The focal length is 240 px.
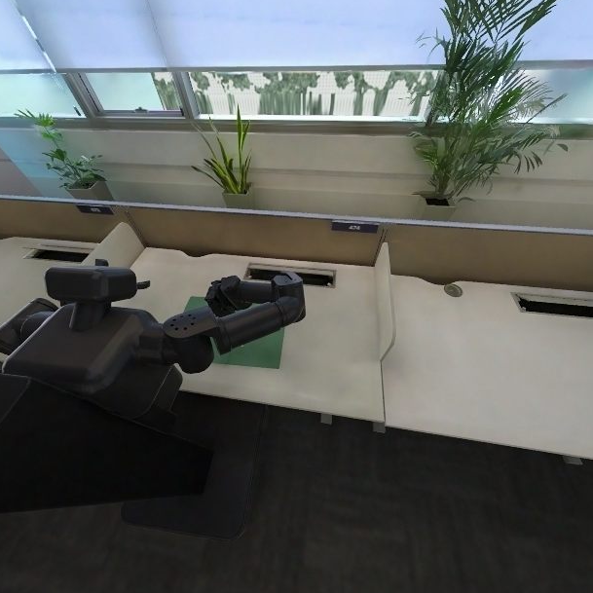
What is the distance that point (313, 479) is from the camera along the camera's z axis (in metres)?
1.33

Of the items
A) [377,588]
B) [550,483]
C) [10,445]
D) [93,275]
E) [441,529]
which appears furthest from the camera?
[550,483]

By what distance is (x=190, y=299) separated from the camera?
1216 millimetres

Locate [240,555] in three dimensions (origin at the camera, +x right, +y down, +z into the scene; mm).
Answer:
(-293, 1304, 1130)

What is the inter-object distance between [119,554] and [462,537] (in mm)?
1740

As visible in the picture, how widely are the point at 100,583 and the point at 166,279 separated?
4.966 feet

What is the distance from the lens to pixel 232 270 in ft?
4.43

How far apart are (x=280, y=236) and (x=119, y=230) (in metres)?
0.88

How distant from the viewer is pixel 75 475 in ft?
1.45

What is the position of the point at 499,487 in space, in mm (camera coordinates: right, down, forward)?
(1111, 1066, 1312)

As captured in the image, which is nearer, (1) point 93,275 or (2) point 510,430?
(1) point 93,275

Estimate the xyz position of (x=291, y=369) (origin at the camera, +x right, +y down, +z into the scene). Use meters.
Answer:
(-0.029, 0.309, 0.977)

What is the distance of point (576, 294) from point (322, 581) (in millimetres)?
1906

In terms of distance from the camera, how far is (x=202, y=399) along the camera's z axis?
1308mm

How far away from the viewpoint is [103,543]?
115.0 centimetres

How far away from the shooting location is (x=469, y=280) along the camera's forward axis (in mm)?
1381

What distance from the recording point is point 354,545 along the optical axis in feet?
3.80

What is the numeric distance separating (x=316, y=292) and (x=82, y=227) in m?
1.52

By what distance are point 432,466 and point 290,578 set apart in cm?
93.8

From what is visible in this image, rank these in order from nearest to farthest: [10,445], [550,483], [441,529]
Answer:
1. [10,445]
2. [441,529]
3. [550,483]

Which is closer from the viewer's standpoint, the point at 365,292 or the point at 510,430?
the point at 510,430

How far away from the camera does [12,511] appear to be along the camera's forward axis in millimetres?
347
